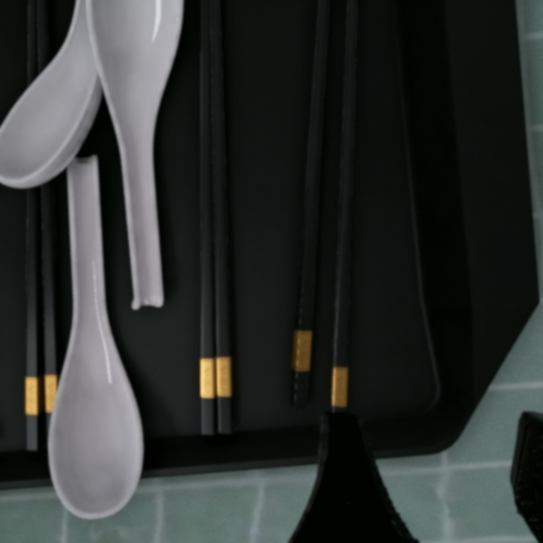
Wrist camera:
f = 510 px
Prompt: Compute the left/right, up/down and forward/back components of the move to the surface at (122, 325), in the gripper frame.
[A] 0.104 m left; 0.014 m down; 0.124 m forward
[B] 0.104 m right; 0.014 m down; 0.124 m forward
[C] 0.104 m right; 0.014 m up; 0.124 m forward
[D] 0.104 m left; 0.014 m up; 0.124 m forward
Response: A

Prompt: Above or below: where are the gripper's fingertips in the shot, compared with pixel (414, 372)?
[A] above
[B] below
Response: B

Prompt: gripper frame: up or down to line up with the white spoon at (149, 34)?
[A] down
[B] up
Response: B

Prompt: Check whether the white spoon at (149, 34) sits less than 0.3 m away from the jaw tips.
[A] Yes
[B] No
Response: A

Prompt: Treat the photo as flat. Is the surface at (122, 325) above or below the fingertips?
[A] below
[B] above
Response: B

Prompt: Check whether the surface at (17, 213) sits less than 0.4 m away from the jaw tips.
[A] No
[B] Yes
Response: B

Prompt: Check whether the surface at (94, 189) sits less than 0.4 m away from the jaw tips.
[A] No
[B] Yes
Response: B

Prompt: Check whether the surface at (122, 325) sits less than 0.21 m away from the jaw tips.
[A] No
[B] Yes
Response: B

